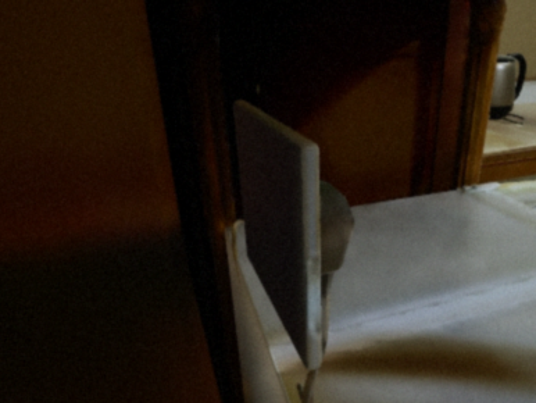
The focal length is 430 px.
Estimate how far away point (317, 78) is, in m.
0.672
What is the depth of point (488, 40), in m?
0.676
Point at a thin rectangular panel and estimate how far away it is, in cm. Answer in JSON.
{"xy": [288, 196], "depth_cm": 16.7}
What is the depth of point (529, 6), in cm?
156.4
